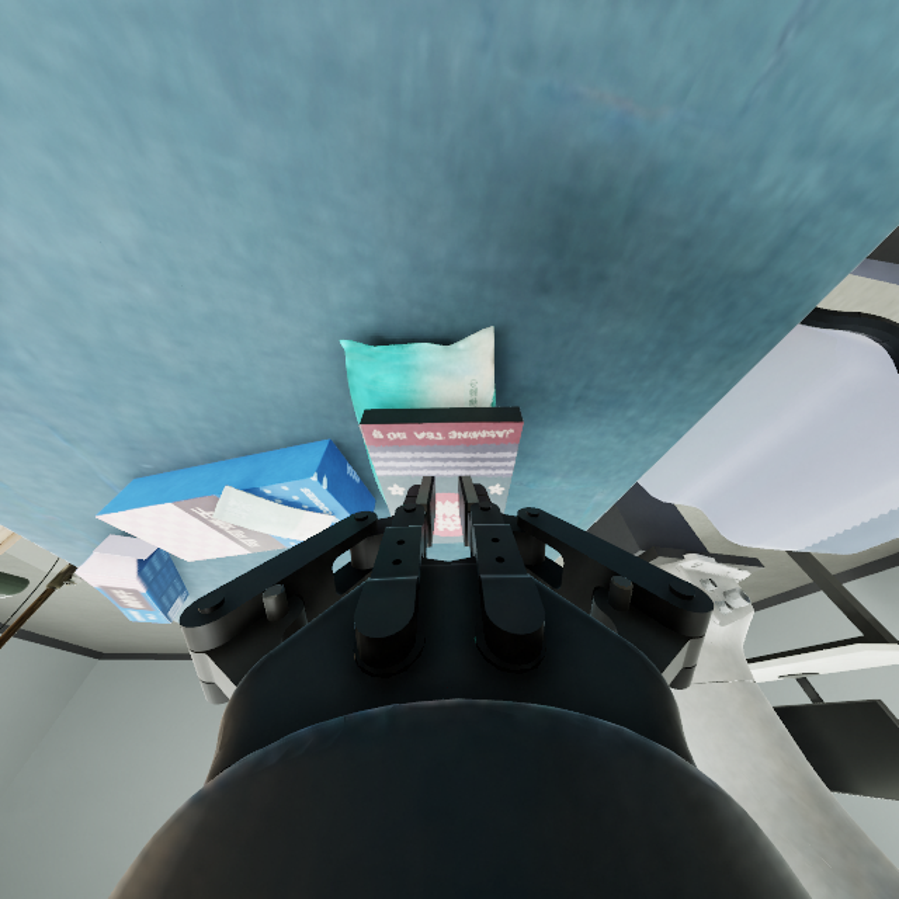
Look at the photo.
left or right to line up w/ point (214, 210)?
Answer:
Left, judging by the image.
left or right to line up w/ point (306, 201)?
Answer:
Left, judging by the image.
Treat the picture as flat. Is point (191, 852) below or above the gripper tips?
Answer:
Point (191, 852) appears below the gripper tips in the picture.
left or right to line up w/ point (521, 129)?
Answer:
Right, judging by the image.
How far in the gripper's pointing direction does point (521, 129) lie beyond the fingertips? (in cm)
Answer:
Point (521, 129) is 1.3 cm ahead.
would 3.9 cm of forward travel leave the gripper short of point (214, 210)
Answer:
No.
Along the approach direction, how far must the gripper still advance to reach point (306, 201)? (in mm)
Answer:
23 mm along the approach axis.
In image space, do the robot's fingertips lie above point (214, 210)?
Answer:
No.
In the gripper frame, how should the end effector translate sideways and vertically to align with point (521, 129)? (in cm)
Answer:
Move the gripper 3.3 cm right and 16.8 cm up.
